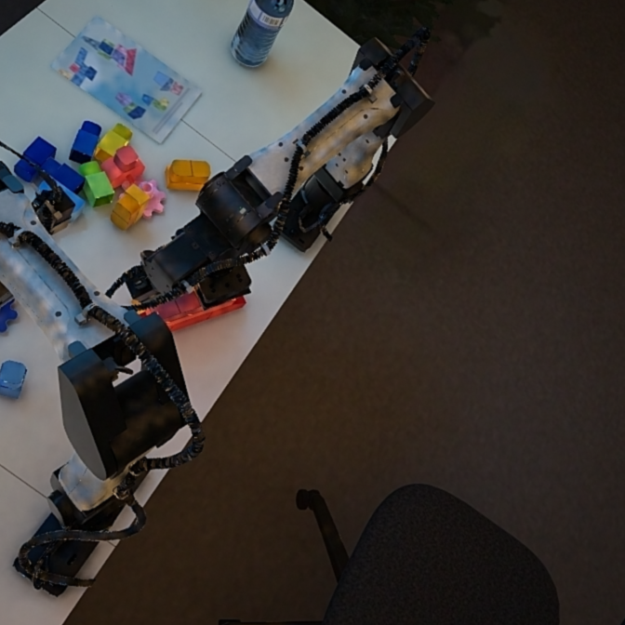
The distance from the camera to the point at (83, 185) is 116 cm.
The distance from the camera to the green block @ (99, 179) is 115 cm.
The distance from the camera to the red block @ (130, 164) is 115 cm.
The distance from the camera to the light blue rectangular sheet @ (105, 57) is 126 cm.
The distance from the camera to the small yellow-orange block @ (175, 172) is 119 cm.
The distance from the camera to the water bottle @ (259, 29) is 129 cm.
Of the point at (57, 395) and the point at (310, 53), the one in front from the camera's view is the point at (57, 395).
